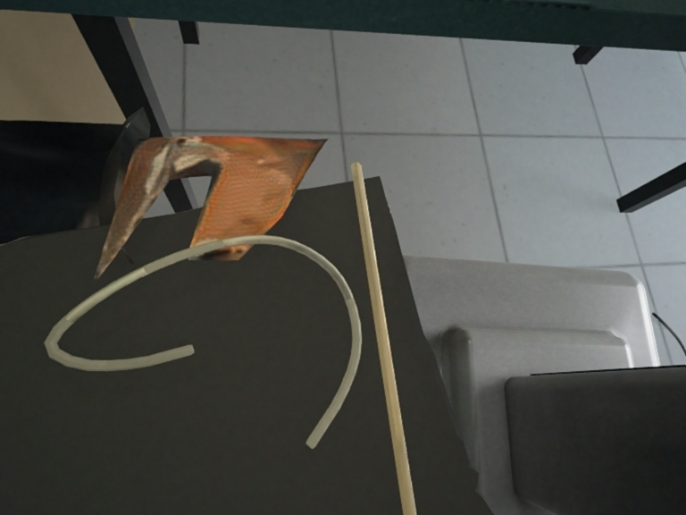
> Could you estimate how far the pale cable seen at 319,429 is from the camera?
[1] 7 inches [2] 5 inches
[1]
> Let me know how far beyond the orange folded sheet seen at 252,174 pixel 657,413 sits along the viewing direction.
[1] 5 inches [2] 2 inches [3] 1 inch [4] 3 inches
[1]
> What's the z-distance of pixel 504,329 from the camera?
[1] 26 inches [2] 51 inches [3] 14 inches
[1]
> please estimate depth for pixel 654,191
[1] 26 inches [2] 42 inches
[2]
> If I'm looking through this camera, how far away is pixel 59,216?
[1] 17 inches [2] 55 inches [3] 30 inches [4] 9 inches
[4]
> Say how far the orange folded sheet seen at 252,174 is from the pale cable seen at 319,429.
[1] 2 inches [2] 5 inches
[2]
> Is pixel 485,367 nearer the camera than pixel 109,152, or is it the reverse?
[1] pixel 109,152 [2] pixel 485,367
[1]
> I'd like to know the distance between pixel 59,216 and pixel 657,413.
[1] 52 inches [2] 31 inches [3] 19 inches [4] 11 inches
[3]
